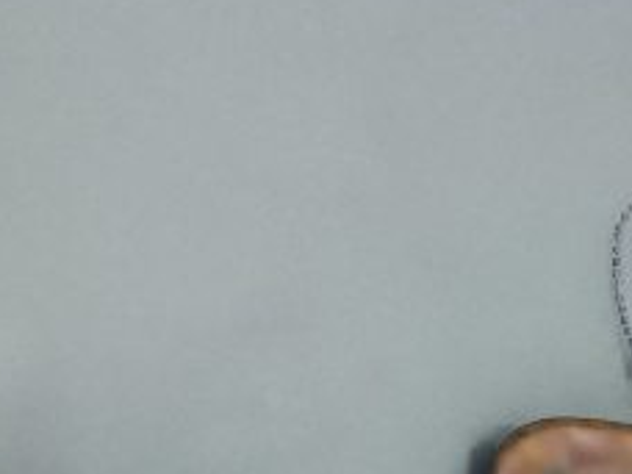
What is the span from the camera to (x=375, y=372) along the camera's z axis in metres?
0.25

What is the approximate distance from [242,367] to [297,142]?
0.147ft

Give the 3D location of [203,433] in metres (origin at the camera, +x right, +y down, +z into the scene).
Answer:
(-0.021, 0.038, 0.252)

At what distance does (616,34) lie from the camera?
0.853ft

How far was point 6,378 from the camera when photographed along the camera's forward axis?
9.87 inches

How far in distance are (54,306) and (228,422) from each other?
0.04 meters

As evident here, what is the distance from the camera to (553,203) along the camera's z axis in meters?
0.26

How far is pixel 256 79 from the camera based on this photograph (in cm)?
25.6

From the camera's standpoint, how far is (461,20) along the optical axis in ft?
0.85

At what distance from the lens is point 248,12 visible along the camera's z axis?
0.26m

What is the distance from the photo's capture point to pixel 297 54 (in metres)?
0.26

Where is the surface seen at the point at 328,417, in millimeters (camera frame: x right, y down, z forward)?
(2, 35, 253)

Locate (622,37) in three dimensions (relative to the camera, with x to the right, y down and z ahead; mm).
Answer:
(61, -39, 260)

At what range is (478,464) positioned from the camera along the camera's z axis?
0.834ft
